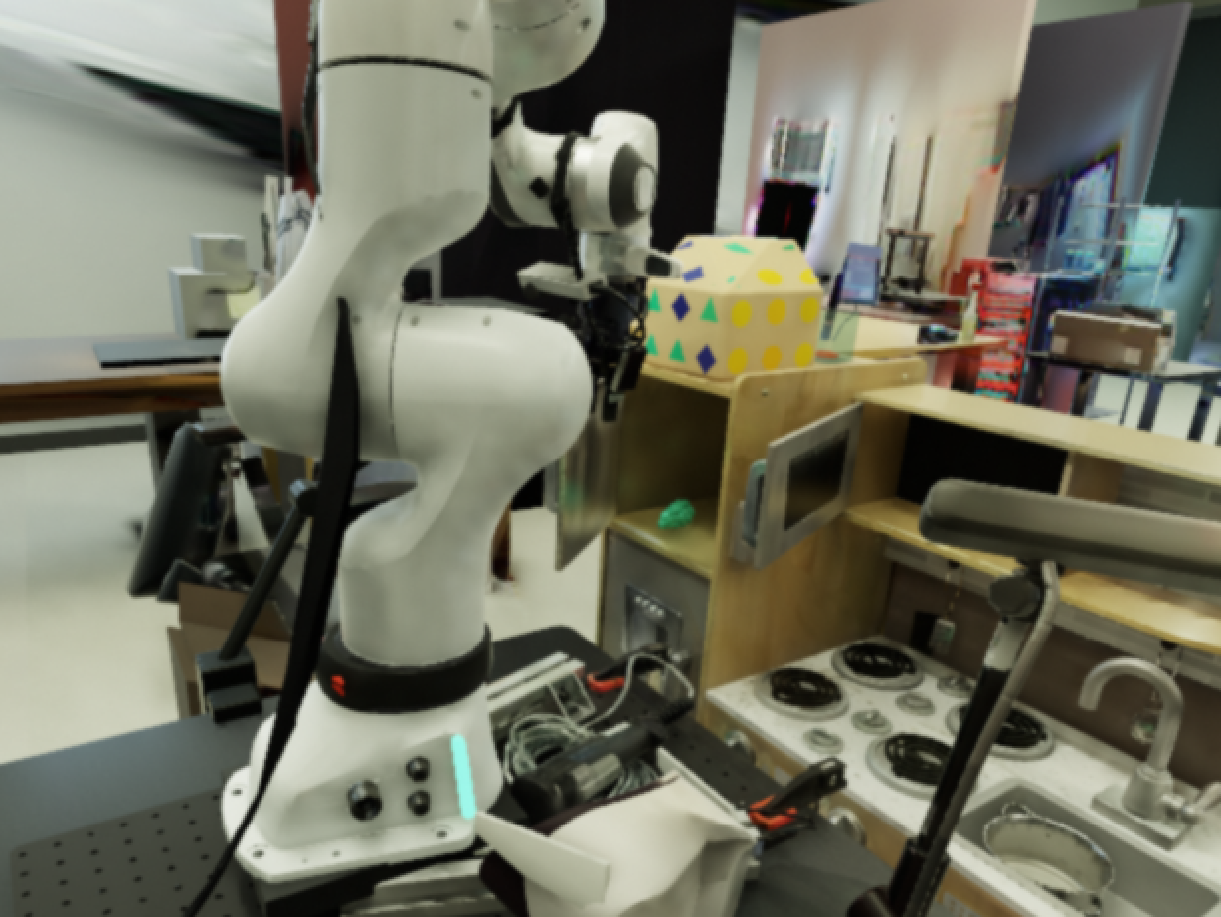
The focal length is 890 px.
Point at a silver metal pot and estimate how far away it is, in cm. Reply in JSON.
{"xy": [1050, 854], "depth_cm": 105.6}
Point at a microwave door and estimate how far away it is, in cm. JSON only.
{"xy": [818, 486], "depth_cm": 118.6}
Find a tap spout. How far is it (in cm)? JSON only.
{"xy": [1160, 681], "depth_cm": 99.1}
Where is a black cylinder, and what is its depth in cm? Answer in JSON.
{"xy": [549, 784], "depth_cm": 73.8}
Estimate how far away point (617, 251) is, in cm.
104.8
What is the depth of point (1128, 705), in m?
1.17
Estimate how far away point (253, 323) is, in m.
0.58
